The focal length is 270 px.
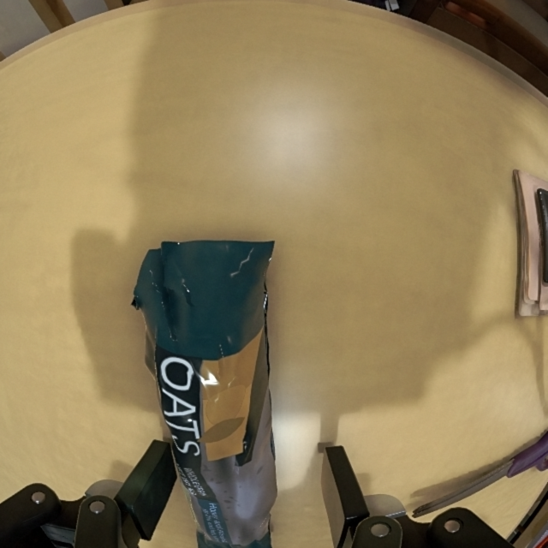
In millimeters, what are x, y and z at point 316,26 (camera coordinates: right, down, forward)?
(21, -123, 91)

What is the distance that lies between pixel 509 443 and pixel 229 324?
0.196 metres

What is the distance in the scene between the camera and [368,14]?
9.1 cm

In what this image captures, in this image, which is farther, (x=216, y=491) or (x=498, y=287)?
(x=498, y=287)

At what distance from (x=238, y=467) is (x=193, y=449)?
0.059 feet

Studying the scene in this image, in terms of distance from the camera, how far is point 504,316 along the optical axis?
97 millimetres

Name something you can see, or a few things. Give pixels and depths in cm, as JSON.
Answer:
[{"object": "snack bar wrapper", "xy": [203, 325], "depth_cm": 6.7}, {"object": "purple scissors", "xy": [459, 497], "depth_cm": 9.0}]

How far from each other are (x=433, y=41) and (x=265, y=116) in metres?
0.120

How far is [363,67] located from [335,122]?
0.039 metres

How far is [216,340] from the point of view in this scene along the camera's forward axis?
6.8cm

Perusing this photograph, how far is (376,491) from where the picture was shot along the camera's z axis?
9.8 cm

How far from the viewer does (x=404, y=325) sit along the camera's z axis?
0.095 meters

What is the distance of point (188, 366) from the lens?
6.6cm

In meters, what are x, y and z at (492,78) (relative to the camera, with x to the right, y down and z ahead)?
(0.137, -0.123, 0.094)

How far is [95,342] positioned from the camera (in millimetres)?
93

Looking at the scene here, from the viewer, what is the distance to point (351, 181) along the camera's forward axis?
9.3 cm

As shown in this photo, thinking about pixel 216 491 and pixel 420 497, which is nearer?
pixel 216 491
